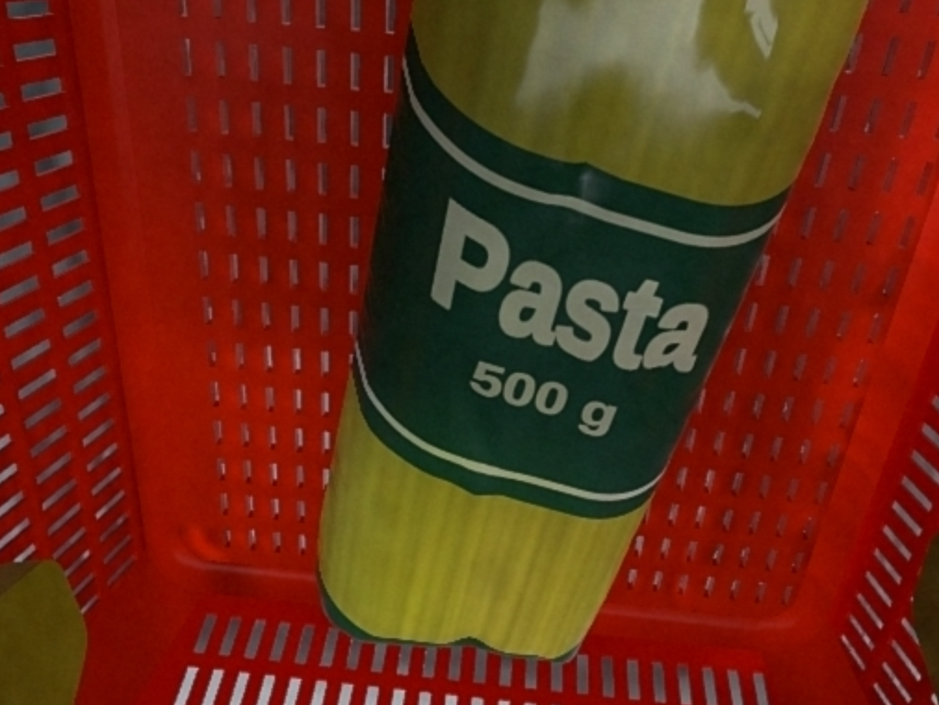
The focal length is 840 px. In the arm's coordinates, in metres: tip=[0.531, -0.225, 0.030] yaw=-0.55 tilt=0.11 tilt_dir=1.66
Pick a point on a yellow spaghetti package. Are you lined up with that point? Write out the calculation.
Yellow spaghetti package: pixel (702, 32)
Where the gripper would land: (512, 294)
Error right in the image ≈ 0.033 m
Error up in the image ≈ 0.047 m
Image right, in the arm's axes = (cos(yaw), sin(yaw)) = (cos(-0.55), sin(-0.55)) = (0.853, -0.523)
Image up, in the arm's axes = (-sin(yaw), cos(yaw)) = (0.523, 0.853)
Move = error right * image right + error up * image up = 0.033 * (0.853, -0.523) + 0.047 * (0.523, 0.853) = (0.053, 0.023) m
Goal = tip + move = (0.531, -0.225) + (0.053, 0.023) = (0.584, -0.202) m
Length of the move = sqrt(0.053^2 + 0.023^2) = 0.058 m
Lined up (within 0.02 m)? 0.058 >= 0.02, so no
